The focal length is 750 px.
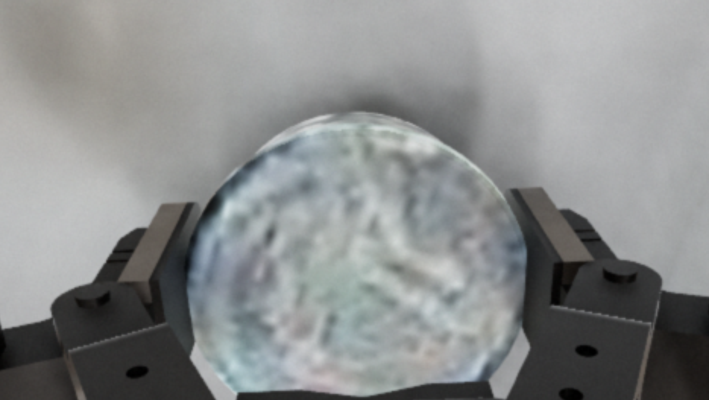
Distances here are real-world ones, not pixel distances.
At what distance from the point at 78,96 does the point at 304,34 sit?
2.01 inches

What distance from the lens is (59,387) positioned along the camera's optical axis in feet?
0.35

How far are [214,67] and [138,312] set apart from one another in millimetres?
72

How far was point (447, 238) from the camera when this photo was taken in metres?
0.13

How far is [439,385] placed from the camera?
9.1 centimetres

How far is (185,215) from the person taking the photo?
0.468 ft

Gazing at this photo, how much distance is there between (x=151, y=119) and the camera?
16.7 cm

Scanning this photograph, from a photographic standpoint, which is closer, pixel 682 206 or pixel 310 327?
pixel 310 327

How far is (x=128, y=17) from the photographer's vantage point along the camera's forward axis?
0.16m

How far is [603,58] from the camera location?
0.17m

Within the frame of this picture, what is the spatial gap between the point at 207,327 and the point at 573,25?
0.10m

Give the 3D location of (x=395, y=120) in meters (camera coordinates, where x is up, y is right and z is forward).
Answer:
(0.015, 0.008, 0.149)

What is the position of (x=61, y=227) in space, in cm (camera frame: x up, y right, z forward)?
(-0.7, -6.9, 17.6)

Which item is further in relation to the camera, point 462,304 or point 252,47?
point 252,47

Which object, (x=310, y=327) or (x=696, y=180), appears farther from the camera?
(x=696, y=180)

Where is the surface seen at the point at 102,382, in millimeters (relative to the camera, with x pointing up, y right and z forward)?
(-20, -28, 82)

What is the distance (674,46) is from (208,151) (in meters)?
0.10

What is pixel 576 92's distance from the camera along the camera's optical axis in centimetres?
16.7

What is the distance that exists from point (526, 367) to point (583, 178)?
10.2 centimetres

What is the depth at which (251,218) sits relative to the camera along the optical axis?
132mm
